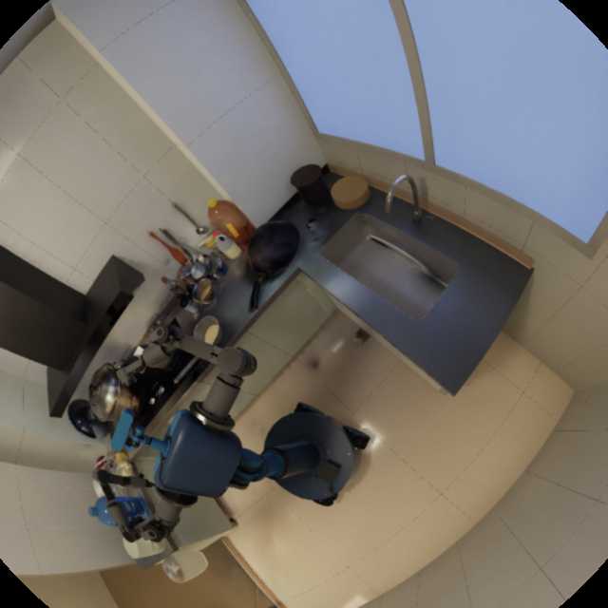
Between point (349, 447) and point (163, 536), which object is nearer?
point (163, 536)

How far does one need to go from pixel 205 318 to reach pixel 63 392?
0.902m

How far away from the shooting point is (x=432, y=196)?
1.077 metres

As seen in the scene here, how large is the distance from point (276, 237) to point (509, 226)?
1.054 m

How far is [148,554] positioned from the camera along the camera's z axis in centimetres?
84.5

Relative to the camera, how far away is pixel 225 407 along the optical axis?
816mm

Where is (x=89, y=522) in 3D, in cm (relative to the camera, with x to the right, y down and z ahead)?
(-139.2, 141.7, 96.5)

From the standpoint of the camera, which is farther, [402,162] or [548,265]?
[402,162]

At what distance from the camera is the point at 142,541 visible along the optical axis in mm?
864

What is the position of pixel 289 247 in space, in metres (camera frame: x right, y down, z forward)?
(-0.073, -0.279, 1.327)

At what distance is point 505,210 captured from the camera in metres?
0.781

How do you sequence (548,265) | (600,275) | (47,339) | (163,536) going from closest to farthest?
(600,275) → (163,536) → (548,265) → (47,339)

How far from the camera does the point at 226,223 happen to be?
1357mm

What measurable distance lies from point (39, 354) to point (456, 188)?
202.7 cm

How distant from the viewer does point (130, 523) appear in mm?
751

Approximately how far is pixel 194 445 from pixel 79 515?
146.0cm

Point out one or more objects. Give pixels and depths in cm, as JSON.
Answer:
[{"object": "large orange-brown bottle", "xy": [240, 231], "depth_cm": 142.9}, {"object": "dark pot", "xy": [307, 180], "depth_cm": 133.3}, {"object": "black wok", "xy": [268, 238], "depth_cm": 132.3}, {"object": "black range hood", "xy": [67, 329], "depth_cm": 93.9}]

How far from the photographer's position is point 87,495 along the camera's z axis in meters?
1.131
